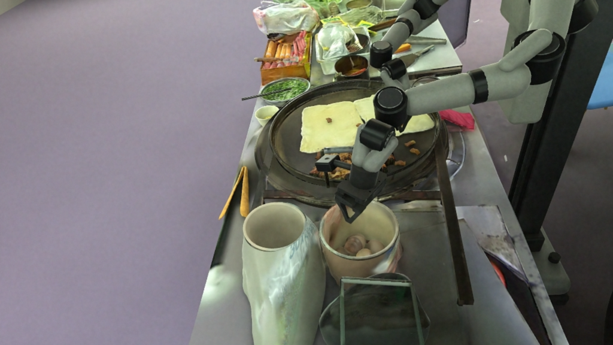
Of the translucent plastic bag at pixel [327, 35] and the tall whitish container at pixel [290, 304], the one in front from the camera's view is the tall whitish container.
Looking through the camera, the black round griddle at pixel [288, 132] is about 140 centimeters away.
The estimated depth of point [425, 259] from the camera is 99 centimeters.
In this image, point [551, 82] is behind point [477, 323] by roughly 24 centimeters.
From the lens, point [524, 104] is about 113 centimeters away.
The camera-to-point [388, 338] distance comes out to 75 centimeters.
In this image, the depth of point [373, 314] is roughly 75 centimeters.
